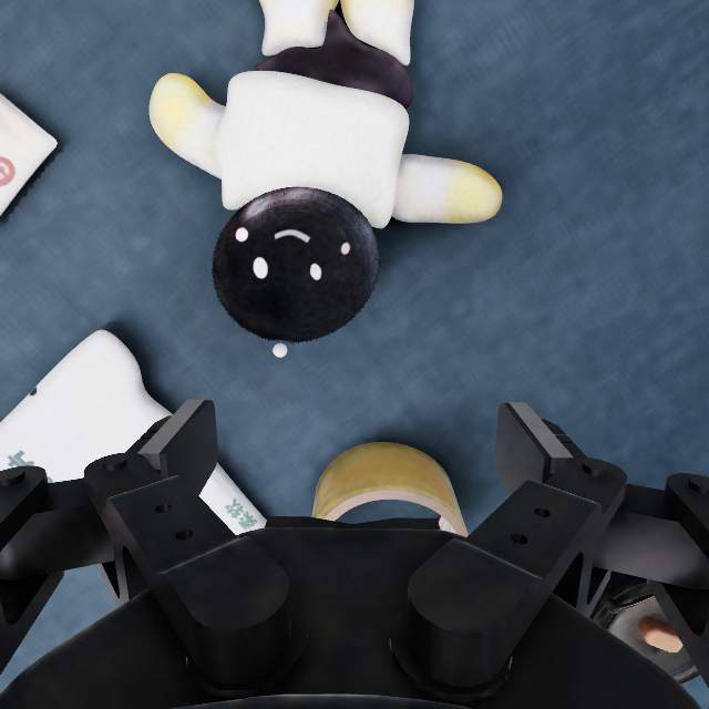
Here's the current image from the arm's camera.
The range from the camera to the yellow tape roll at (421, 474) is 28.1 centimetres.
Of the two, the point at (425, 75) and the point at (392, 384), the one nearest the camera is the point at (425, 75).
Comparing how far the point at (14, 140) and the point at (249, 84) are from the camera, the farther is the point at (14, 140).
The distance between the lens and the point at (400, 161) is 24.2 centimetres.
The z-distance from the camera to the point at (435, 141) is 26.4 centimetres.
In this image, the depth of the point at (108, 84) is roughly 25.9 centimetres.
